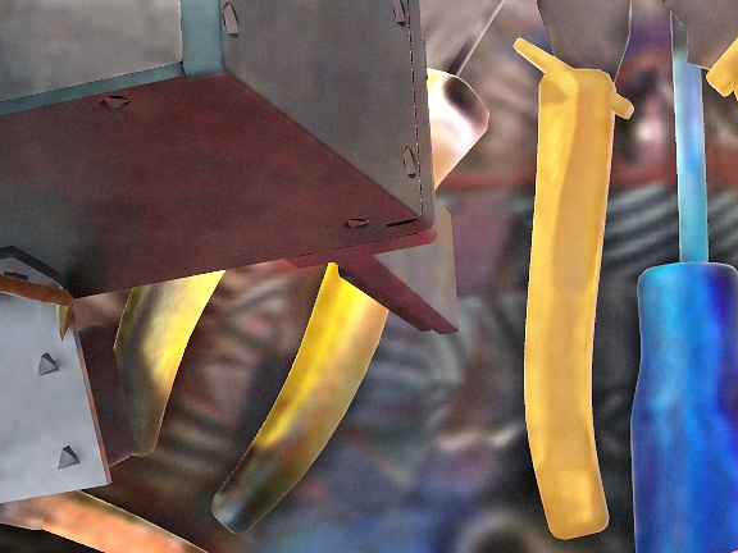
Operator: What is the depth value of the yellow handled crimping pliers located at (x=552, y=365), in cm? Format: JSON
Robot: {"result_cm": 70.9}
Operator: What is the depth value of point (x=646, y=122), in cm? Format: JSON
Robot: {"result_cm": 72.8}
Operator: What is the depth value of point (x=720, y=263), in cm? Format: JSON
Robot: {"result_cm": 72.9}
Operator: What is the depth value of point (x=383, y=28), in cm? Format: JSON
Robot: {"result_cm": 52.7}
